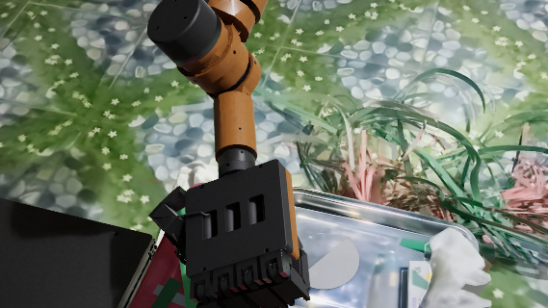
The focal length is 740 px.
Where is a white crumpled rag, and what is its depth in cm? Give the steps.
Pixel: (450, 253)
Opposite edges: (423, 295), (483, 259)
Apparent size = √((483 - 423)² + (295 - 259)²) = 70 px
Real size ≈ 9.3 cm
Depth = focal length × real size / apparent size = 740 × 9.3 / 70 = 98.3 cm
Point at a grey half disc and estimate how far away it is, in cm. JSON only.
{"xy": [326, 273], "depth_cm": 102.3}
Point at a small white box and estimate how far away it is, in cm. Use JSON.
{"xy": [417, 282], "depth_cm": 98.8}
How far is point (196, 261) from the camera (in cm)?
82.8
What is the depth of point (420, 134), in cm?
168.8
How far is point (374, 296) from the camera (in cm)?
100.1
